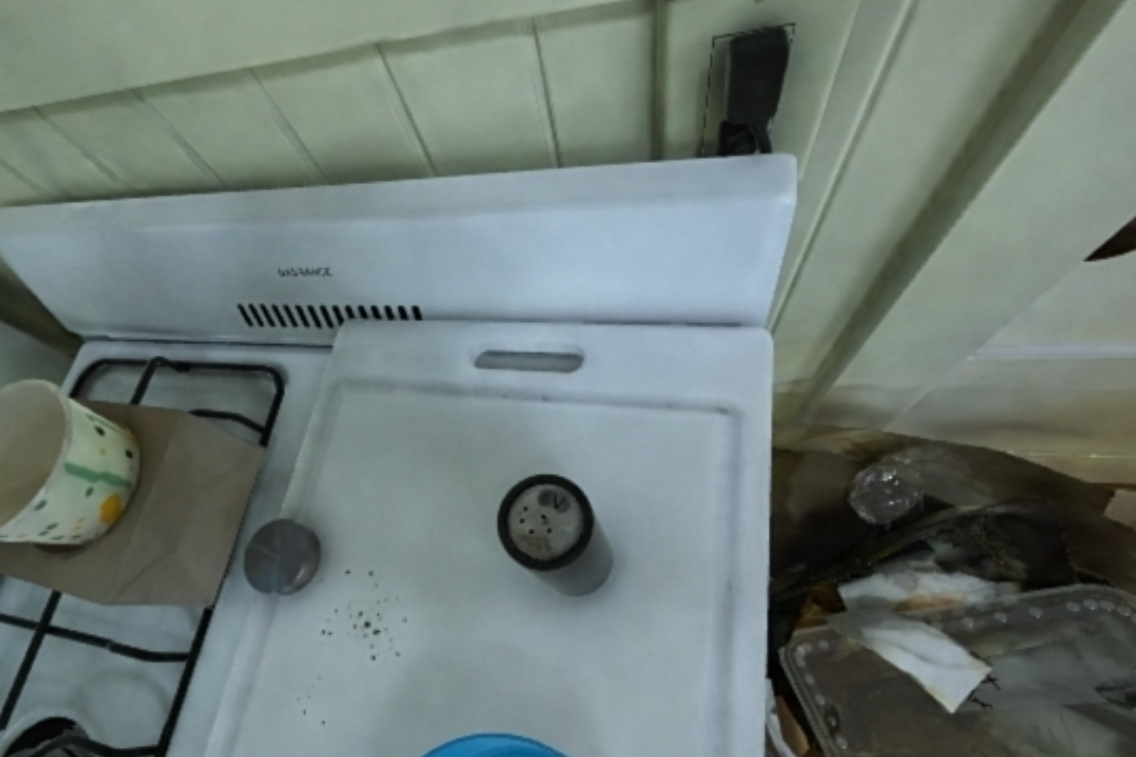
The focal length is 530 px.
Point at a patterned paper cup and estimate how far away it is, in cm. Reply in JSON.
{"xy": [24, 462], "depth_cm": 31.6}
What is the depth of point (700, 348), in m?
0.312
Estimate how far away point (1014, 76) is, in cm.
25.5
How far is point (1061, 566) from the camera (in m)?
0.373
